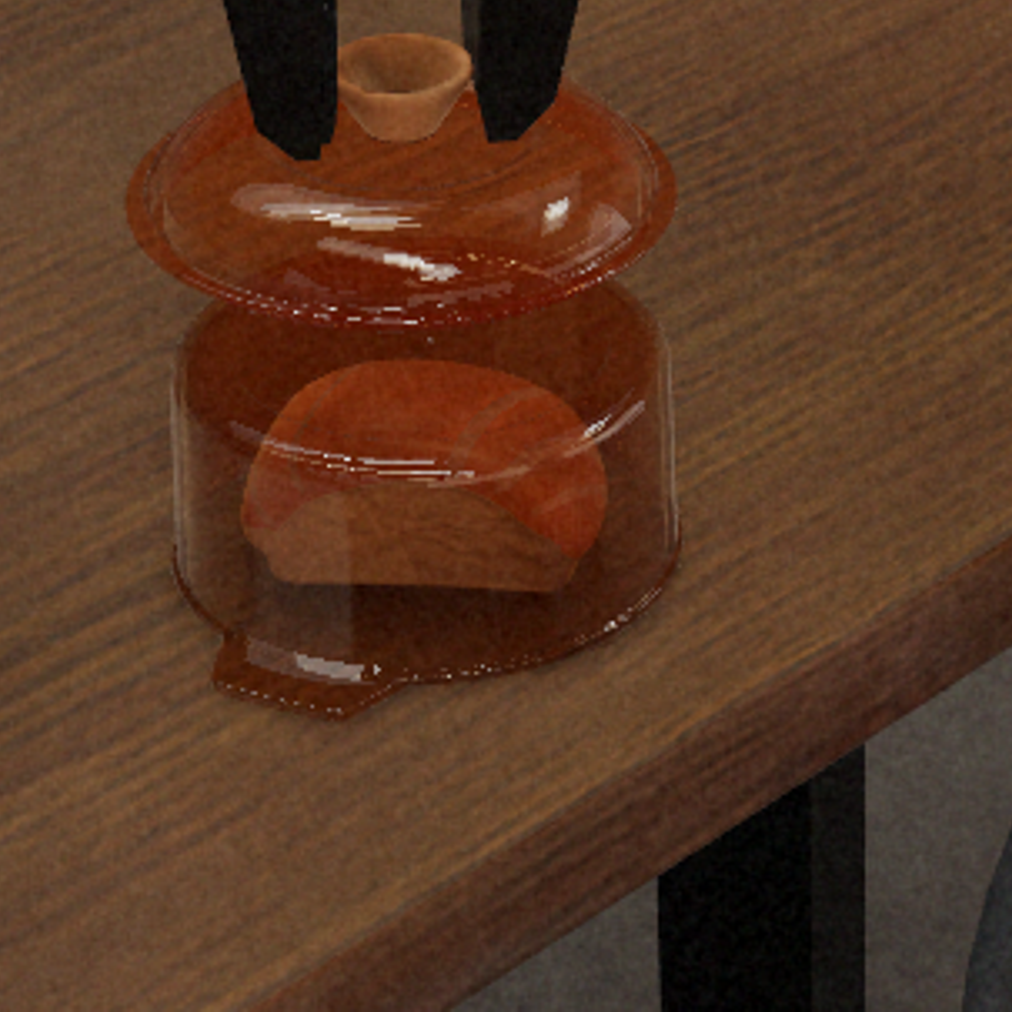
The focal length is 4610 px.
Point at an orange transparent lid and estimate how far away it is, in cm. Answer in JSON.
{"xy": [425, 175], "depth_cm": 72.1}
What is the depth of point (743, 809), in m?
0.726
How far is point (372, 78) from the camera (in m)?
0.736
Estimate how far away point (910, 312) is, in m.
0.844
